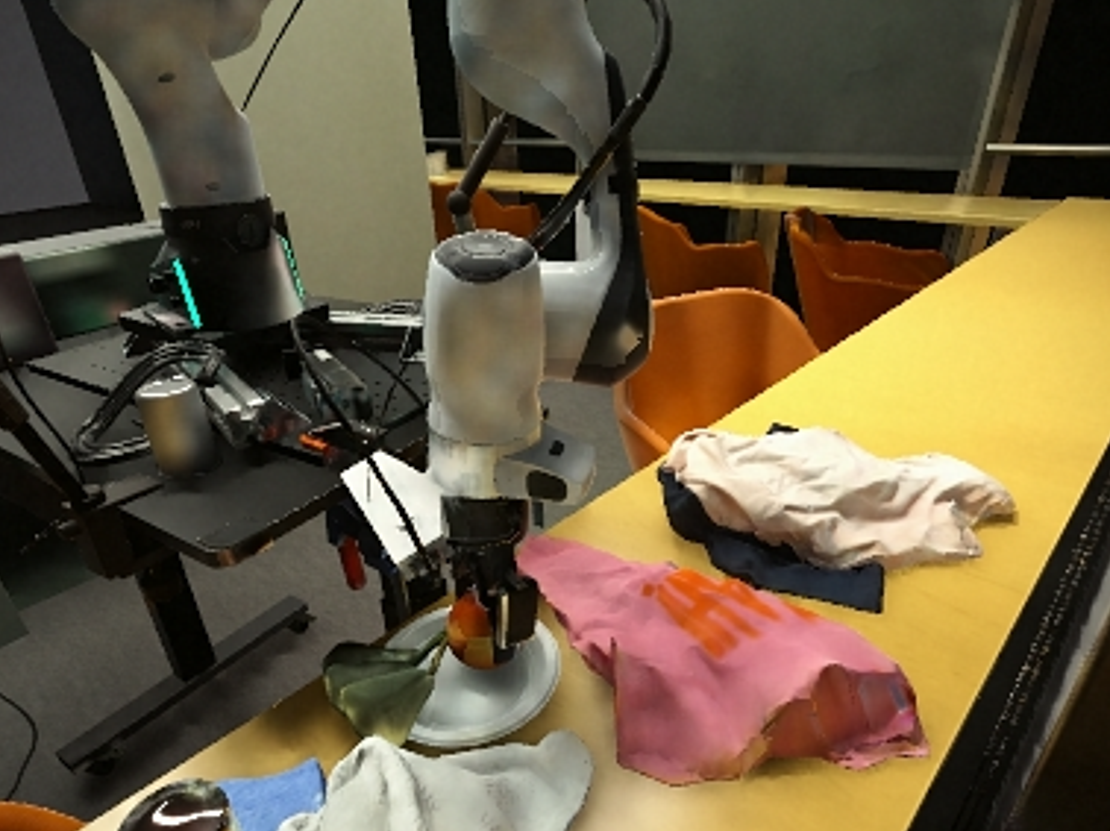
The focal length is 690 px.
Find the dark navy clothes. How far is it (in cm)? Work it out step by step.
Location: (800, 577)
Edge pixels: (663, 503), (883, 607)
Size in pixels = sqrt((883 - 663)^2 + (607 - 503)^2) = 243 px
True size ≈ 25.7 cm
Depth = focal length * true size / size in pixels = 690 * 25.7 / 243 = 73.0 cm
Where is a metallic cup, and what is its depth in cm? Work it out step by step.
Location: (189, 427)
Edge pixels: (161, 378), (194, 478)
Size in pixels = sqrt((194 - 161)^2 + (478 - 378)^2) = 105 px
True size ≈ 9.7 cm
Depth = focal length * true size / size in pixels = 690 * 9.7 / 105 = 63.7 cm
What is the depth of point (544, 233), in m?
0.586
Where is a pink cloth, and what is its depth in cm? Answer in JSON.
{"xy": [703, 703], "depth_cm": 56.0}
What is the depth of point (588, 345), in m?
0.533
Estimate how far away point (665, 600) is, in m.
0.654
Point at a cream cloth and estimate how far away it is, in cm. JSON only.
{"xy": [791, 483], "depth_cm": 79.6}
